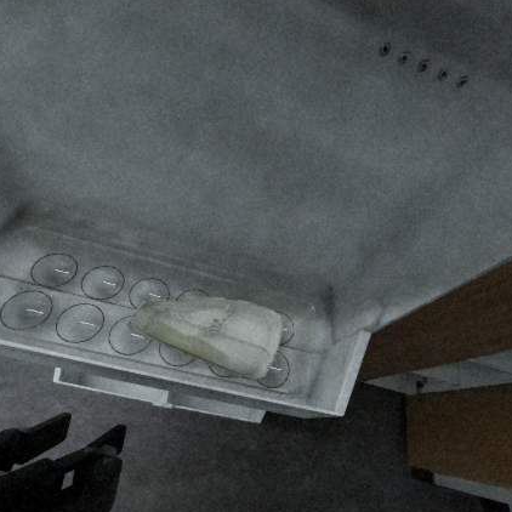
How far does the camera sit from the translucent dish, in cm? Tell me briefly. -> Roughly 29.1 cm from the viewpoint.
3 cm wide hole, the translucent dish pass or not
Reply YES or NO. -> NO
Please, the length of the translucent dish, in cm? Tell me briefly. -> Maybe 14.6 cm.
